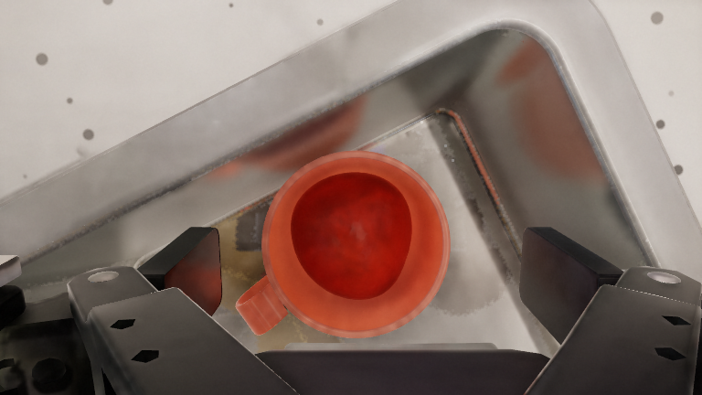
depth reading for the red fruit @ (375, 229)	131 mm.
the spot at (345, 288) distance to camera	140 mm.
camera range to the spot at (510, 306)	175 mm.
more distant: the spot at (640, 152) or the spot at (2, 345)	The spot at (640, 152).
